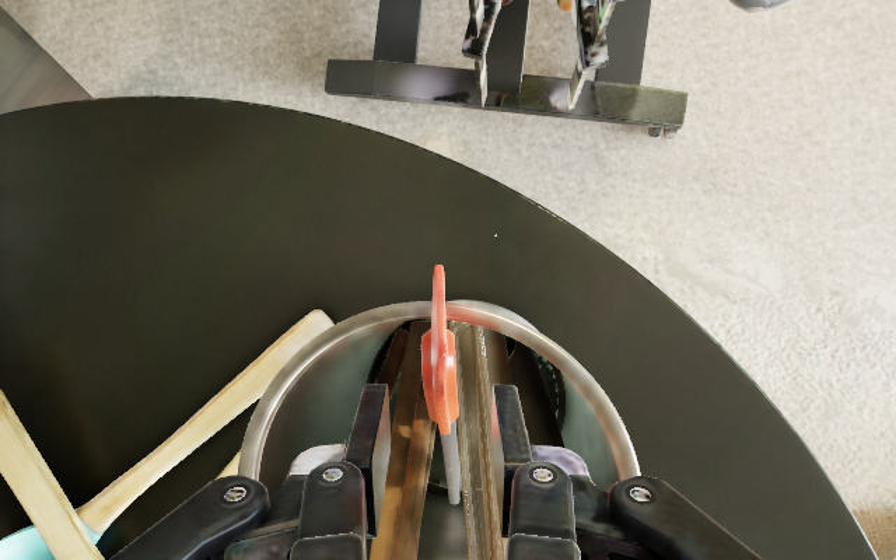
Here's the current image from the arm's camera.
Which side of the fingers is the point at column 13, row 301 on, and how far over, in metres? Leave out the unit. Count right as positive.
-0.299
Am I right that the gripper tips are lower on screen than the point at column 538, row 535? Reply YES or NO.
NO
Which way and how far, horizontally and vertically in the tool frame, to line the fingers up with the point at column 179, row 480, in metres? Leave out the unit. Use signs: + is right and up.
-0.179, -0.160
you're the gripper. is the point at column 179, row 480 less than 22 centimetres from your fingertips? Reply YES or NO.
NO
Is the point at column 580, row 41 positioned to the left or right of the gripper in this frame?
right
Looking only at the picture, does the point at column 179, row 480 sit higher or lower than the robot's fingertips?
lower
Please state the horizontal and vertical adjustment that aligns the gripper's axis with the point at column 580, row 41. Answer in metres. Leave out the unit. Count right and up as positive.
0.108, 0.128
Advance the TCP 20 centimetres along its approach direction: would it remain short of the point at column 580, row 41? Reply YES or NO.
YES
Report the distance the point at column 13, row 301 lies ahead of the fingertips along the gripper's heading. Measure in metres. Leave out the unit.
0.217
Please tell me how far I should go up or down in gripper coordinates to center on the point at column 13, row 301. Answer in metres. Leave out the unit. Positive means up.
-0.048
